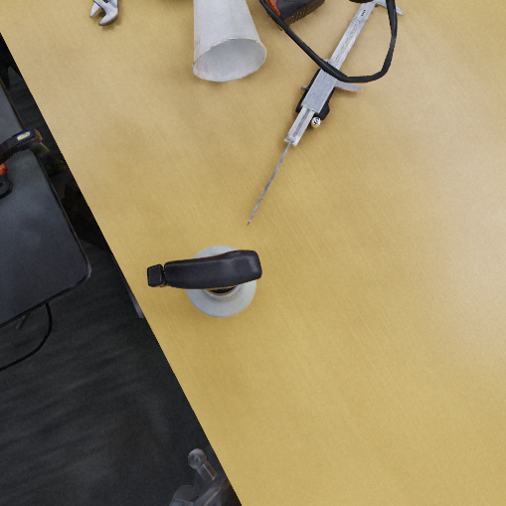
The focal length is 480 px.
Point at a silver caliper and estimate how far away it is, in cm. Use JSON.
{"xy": [325, 86], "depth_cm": 59.1}
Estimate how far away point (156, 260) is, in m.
0.58
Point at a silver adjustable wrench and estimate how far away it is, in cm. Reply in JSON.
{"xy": [111, 7], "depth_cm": 64.0}
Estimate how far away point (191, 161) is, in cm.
60.2
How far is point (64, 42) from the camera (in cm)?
64.8
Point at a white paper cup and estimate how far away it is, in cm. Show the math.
Location: (236, 32)
Edges: (193, 26), (255, 26)
Apparent span = 255 − 193 = 62 px
Actual span ≈ 7.4 cm
Distance = focal length × actual span ÷ apparent span = 480 × 7.4 ÷ 62 = 57.3 cm
